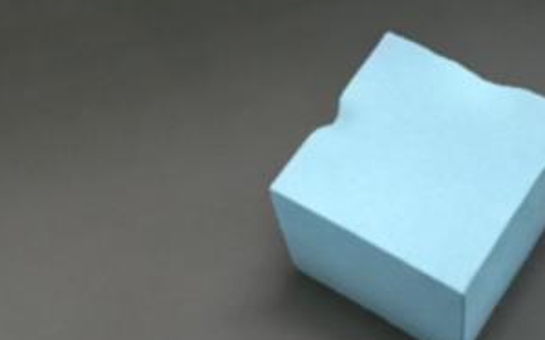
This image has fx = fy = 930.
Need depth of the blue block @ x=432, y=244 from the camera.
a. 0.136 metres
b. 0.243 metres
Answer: b
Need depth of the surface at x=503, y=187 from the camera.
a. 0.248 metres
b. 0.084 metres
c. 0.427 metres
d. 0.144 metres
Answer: a
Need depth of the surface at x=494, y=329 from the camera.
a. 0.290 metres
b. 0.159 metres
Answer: a
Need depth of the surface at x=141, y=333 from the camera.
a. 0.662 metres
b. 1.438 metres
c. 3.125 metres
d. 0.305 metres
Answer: d
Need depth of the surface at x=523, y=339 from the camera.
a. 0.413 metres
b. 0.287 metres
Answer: b
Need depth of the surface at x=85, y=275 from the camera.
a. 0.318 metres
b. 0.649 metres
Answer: a
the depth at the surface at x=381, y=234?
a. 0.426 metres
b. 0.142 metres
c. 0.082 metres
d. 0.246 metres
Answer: d
